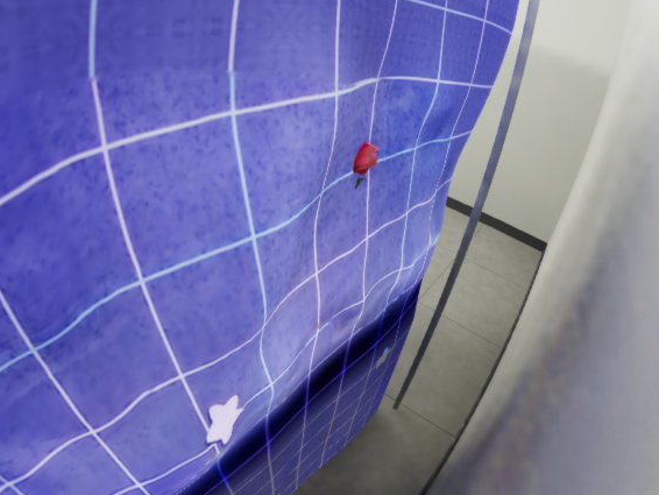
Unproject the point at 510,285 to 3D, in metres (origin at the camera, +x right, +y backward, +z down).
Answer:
(1.074, -2.008, 0.230)

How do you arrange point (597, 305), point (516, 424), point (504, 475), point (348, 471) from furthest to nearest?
point (348, 471)
point (516, 424)
point (597, 305)
point (504, 475)

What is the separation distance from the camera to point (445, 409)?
1313 mm

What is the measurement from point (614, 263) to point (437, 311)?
626 mm

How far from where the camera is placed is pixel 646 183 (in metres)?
0.359

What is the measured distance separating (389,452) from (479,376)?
559 millimetres

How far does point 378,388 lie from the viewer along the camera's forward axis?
102.6 centimetres

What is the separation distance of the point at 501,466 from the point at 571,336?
21.6 centimetres

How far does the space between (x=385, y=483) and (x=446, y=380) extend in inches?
21.29

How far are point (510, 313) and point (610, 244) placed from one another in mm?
1496

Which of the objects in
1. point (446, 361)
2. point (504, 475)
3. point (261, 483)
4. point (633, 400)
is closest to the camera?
point (633, 400)

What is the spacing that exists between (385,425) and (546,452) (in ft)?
3.473

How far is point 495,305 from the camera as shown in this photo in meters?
1.851

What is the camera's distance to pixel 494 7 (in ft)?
1.513

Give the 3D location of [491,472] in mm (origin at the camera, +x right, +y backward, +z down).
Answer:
(235, -435, 329)

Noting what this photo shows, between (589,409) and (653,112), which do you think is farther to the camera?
(653,112)

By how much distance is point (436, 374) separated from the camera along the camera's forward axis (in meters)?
1.456

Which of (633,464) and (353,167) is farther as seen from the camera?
(353,167)

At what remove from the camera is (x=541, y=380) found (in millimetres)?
494

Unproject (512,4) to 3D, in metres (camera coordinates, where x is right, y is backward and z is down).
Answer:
(0.312, -0.482, -0.417)

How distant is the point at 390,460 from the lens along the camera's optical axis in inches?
44.30

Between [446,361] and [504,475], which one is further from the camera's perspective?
[446,361]

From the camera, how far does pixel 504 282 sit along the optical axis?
2.030 metres
